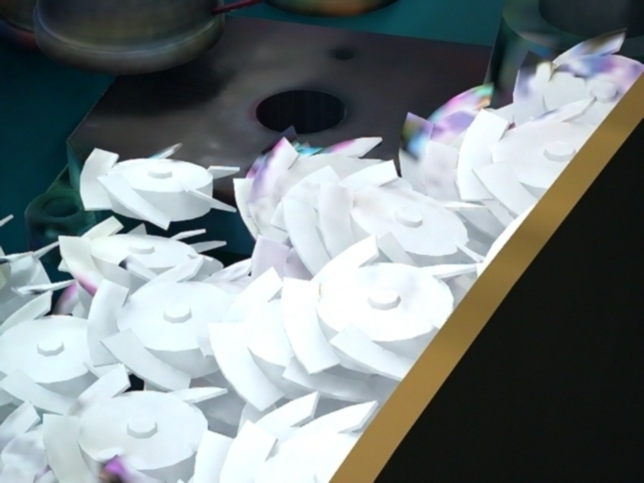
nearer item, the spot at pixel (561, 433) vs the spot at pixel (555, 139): the spot at pixel (561, 433)
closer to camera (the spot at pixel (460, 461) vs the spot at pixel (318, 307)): the spot at pixel (460, 461)
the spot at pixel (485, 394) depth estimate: 181 mm
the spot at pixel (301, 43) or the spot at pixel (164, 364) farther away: the spot at pixel (301, 43)
